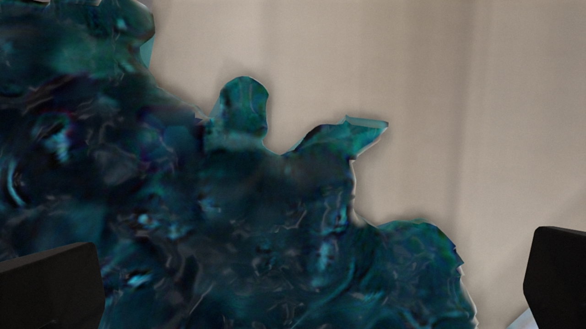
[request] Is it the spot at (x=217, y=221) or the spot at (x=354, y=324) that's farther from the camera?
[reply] It's the spot at (x=354, y=324).
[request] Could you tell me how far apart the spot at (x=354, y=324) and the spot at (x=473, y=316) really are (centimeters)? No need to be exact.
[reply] It comes to 4 cm.
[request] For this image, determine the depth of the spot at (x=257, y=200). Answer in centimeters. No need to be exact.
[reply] It's about 16 cm away.
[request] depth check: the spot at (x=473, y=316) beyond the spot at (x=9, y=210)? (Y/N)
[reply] Y
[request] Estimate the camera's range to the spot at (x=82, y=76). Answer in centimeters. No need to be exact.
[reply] It's roughly 16 cm from the lens.
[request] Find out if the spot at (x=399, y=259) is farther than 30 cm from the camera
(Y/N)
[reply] N
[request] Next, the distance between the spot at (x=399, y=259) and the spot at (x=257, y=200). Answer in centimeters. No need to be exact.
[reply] I'd say 6 cm.
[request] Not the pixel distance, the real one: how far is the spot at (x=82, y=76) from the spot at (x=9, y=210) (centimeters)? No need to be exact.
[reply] My estimate is 5 cm.
